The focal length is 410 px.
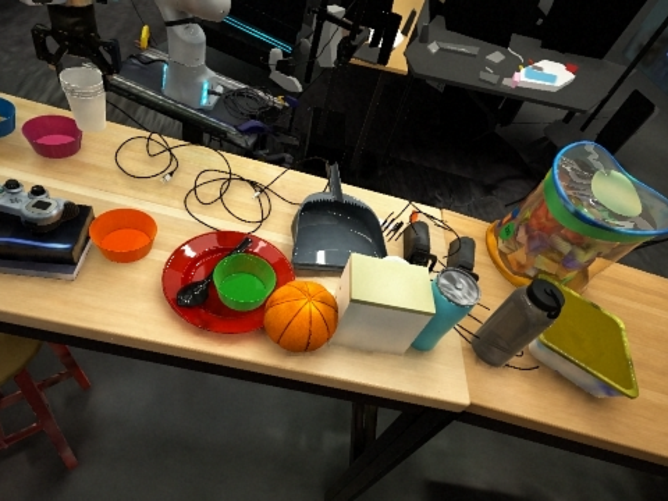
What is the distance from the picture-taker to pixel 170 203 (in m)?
0.951

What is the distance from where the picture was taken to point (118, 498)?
134.2cm

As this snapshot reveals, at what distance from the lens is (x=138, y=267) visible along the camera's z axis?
0.814 metres

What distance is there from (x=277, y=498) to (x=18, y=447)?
2.898ft

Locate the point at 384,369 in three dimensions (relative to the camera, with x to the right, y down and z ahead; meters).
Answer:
(0.099, 0.232, 0.805)

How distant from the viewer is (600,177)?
974mm

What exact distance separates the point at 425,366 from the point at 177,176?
733 millimetres

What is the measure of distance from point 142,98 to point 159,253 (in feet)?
2.562

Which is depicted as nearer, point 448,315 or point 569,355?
point 448,315

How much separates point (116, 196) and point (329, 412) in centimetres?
120.9

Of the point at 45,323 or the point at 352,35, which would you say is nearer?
the point at 45,323

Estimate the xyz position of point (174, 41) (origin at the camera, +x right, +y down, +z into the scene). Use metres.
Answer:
(-0.478, -0.628, 1.234)

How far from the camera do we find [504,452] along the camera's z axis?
177.7cm

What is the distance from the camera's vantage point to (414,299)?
731mm

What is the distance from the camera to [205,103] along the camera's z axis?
1.403 meters

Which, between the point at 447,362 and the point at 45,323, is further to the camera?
the point at 447,362

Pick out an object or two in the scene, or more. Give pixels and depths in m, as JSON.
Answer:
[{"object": "box", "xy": [376, 285], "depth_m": 0.730}, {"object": "green bowl", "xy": [242, 272], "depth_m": 0.862}, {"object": "silver game controller", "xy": [34, 205], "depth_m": 0.709}, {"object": "dark upright container", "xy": [544, 299], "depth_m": 0.737}]

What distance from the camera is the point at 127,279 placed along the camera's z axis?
2.595 ft
